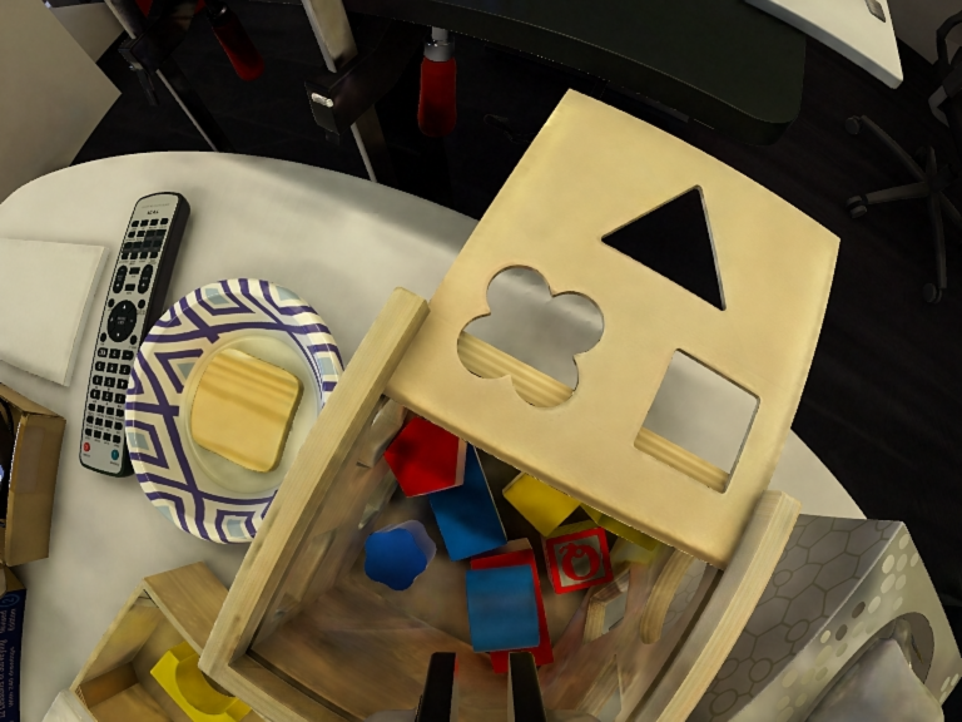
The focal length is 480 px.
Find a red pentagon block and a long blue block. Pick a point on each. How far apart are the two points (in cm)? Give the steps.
Red pentagon block: pixel (432, 456), depth ~ 18.0 cm
Long blue block: pixel (457, 508), depth ~ 22.0 cm
Offset in the image plane ~ 3.4 cm
Depth offset = 22.0 - 18.0 = 4.0 cm
Distance = sqrt(offset in the image plane**2 + depth offset**2) = sqrt(3.4**2 + 4.0**2) = 5.2 cm
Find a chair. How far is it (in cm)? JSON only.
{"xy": [948, 98], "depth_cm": 66.5}
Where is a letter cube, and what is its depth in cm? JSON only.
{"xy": [586, 560], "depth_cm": 21.4}
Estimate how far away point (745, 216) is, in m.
0.150
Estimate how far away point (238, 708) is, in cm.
20.8
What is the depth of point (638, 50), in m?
0.146
